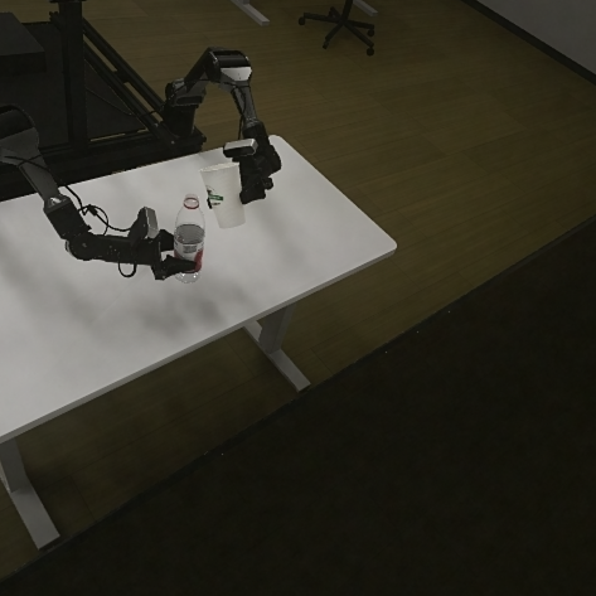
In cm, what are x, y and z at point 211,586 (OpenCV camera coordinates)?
(-25.2, 83.8, 160.4)

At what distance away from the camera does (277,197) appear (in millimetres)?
1654

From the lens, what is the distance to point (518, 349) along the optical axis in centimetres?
256.3

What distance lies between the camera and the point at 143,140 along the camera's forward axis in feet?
5.594

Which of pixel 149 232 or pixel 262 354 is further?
pixel 262 354

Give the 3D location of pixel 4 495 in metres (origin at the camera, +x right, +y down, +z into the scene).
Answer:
(-0.863, 0.582, 1.636)

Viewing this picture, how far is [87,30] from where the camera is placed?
6.494 ft

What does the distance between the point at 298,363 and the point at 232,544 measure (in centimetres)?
74.2

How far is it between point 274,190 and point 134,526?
42.88 inches

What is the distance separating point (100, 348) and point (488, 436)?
5.307 ft

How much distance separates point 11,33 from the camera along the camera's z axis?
1.762 m

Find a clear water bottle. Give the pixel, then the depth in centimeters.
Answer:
(183, 245), 117.1 centimeters

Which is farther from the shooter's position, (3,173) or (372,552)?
(372,552)

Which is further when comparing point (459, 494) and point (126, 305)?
point (459, 494)

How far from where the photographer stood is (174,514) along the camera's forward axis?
171.3 centimetres

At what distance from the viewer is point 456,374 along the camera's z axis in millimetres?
2370

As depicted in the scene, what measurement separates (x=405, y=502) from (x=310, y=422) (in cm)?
42.9

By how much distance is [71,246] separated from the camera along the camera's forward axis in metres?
1.102

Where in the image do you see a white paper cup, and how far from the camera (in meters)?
(227, 192), 1.107 meters
